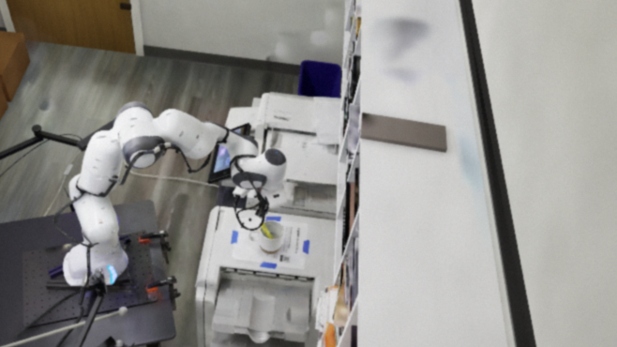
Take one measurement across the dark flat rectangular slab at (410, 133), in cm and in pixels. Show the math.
Real size: about 22.9 cm
Opposite edges: (361, 125), (446, 139)
Size in pixels = sqrt((446 - 361)^2 + (139 - 125)^2) = 86 px
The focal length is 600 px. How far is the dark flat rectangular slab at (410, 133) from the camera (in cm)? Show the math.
Distance from the camera = focal length * real size / size in pixels = 600 * 22.9 / 86 = 159.8 cm
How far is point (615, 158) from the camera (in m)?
0.945
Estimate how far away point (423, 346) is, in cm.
123.7
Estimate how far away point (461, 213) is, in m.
1.460
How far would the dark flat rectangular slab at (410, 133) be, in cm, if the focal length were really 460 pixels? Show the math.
Distance from the camera = focal length * real size / size in pixels = 460 * 22.9 / 86 = 122.5 cm
